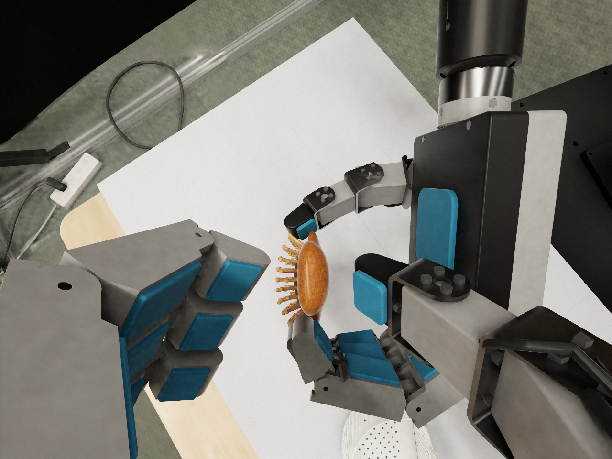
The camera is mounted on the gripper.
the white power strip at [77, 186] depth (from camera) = 107.2 centimeters
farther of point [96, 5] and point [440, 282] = point [96, 5]
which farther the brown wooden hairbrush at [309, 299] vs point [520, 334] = the brown wooden hairbrush at [309, 299]
